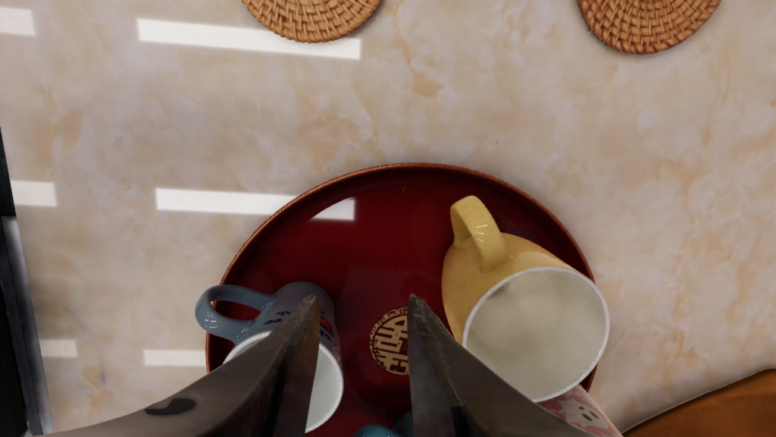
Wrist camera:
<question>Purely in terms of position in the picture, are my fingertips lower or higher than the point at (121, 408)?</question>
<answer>Higher.</answer>
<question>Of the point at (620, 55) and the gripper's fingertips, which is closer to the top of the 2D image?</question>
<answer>The point at (620, 55).</answer>
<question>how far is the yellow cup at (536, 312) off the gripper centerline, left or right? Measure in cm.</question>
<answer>11.1 cm right.</answer>
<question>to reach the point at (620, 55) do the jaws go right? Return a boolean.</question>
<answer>True</answer>
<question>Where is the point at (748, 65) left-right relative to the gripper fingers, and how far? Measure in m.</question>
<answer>0.269 m right.</answer>
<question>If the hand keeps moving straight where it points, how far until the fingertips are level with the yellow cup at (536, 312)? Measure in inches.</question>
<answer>2.3 in.</answer>
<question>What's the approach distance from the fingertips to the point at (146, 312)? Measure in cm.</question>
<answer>7.0 cm.</answer>
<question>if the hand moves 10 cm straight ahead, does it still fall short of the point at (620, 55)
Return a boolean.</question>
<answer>True</answer>
